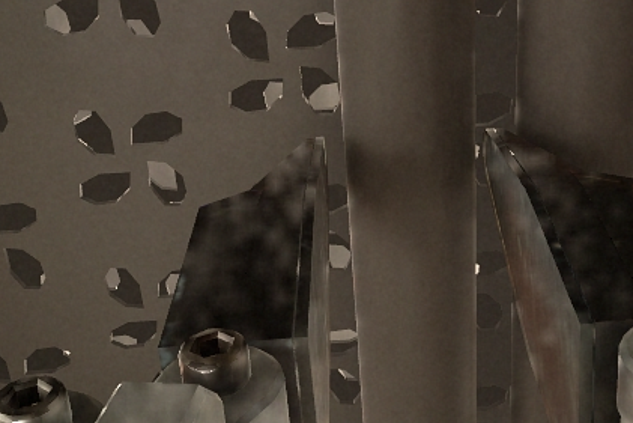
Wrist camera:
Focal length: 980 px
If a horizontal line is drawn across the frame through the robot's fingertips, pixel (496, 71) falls above it.
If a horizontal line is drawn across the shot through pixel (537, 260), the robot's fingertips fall above it.
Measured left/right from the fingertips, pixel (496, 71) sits 1.4 cm right.
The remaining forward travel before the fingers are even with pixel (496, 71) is 0.9 cm.
